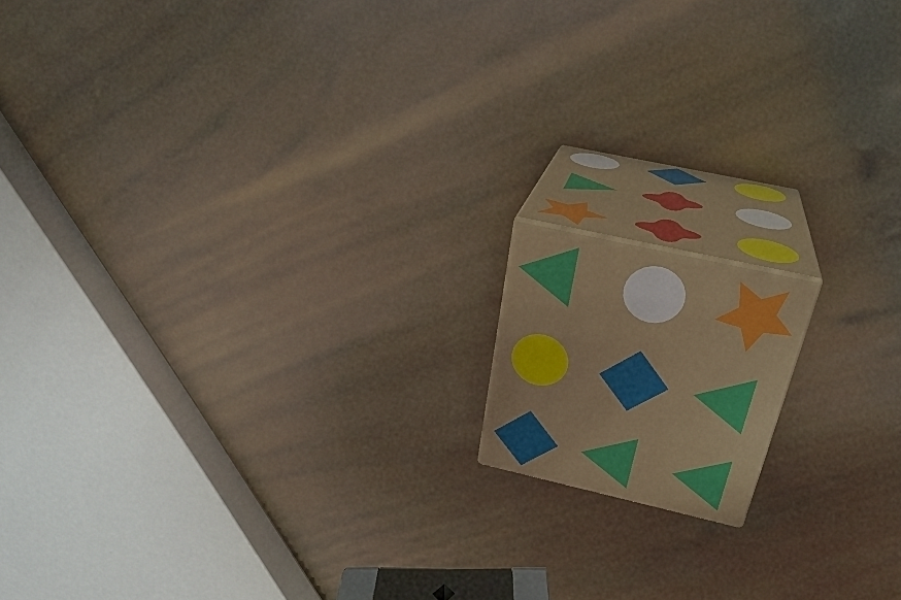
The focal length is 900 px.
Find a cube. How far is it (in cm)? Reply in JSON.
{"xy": [708, 297], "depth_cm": 15.8}
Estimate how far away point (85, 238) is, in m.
0.249
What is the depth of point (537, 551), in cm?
25.9
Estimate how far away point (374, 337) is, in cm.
24.1
